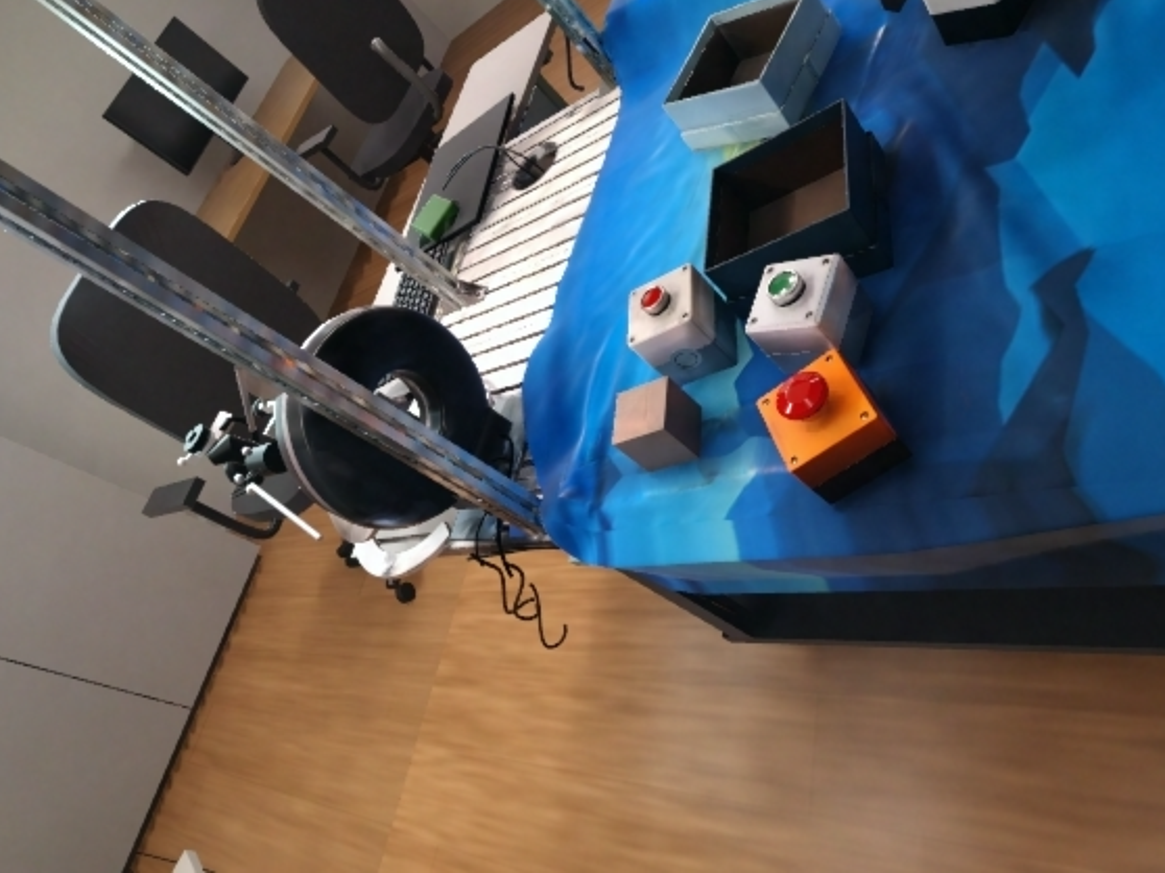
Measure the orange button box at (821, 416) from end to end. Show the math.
True size ≈ 10.1 cm
Edge pixels: (795, 376), (865, 484)
Apparent size = sqrt((865 - 795)^2 + (484 - 376)^2) = 129 px
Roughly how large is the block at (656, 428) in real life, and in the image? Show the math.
True size ≈ 8.7 cm
Edge pixels: (656, 380), (656, 469)
Apparent size = 469 - 380 = 89 px
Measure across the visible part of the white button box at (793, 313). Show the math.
True size ≈ 10.6 cm
Edge pixels: (749, 315), (872, 311)
Apparent size = sqrt((872 - 749)^2 + (315 - 311)^2) = 123 px
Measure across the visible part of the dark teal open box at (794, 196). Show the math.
True size ≈ 15.9 cm
Edge pixels: (706, 231), (872, 166)
Apparent size = sqrt((872 - 706)^2 + (231 - 166)^2) = 178 px
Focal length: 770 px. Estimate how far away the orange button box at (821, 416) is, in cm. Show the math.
Depth = focal length * true size / apparent size = 770 * 10.1 / 129 = 60.3 cm
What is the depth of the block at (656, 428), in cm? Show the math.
Depth = focal length * true size / apparent size = 770 * 8.7 / 89 = 75.3 cm
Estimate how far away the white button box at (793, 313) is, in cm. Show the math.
Depth = focal length * true size / apparent size = 770 * 10.6 / 123 = 66.4 cm
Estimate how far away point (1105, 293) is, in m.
0.536
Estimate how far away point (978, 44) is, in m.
0.739
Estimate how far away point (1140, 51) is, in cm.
61.5
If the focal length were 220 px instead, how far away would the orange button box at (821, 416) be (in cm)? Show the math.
Depth = focal length * true size / apparent size = 220 * 10.1 / 129 = 17.2 cm
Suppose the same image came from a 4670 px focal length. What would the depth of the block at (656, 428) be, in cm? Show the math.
Depth = focal length * true size / apparent size = 4670 * 8.7 / 89 = 456.5 cm
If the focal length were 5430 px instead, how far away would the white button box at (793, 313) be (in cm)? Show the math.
Depth = focal length * true size / apparent size = 5430 * 10.6 / 123 = 468.0 cm
